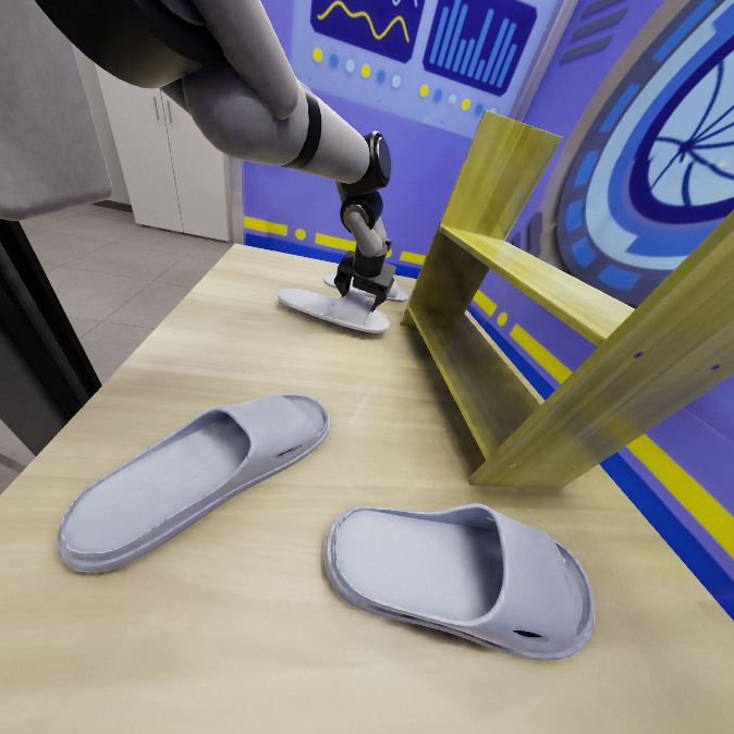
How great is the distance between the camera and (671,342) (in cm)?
23.5

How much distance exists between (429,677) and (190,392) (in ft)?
1.295

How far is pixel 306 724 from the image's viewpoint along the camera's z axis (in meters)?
0.180

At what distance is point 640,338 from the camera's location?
0.227 meters

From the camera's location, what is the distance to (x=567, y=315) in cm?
27.1

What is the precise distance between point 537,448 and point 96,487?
45.6 cm

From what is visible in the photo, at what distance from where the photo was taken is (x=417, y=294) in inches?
24.81

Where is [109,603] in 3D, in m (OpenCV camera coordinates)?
(-0.204, 0.184, 0.189)

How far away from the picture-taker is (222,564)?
22.8 centimetres

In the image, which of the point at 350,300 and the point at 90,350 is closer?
the point at 350,300

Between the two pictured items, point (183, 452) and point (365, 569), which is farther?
point (183, 452)

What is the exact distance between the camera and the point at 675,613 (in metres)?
0.320

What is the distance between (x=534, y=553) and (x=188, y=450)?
368 mm

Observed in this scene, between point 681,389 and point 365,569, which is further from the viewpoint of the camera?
point 681,389

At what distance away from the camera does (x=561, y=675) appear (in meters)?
0.247

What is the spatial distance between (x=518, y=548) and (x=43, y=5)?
48.3 cm

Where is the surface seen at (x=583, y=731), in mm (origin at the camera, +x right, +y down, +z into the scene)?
(165, 285, 225)
